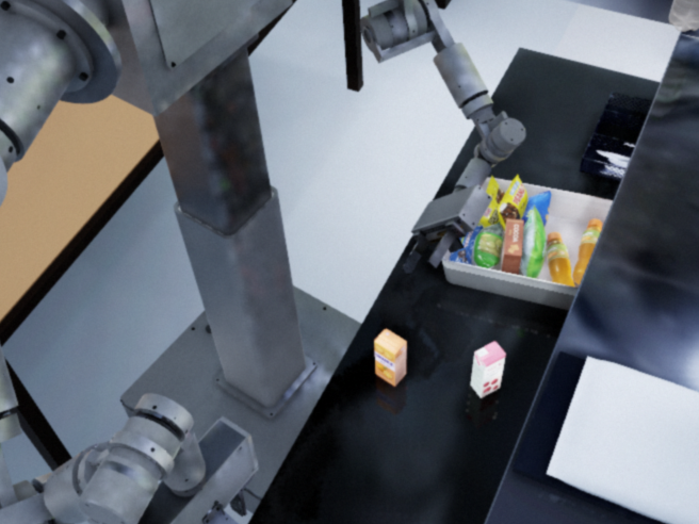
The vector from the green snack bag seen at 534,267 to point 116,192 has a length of 3 ft.
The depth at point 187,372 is 7 ft.
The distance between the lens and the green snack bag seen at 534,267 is 6 ft.
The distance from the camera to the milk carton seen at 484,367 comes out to 5 ft.
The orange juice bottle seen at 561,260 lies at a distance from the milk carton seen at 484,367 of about 1 ft.
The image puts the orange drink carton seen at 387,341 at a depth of 5 ft.
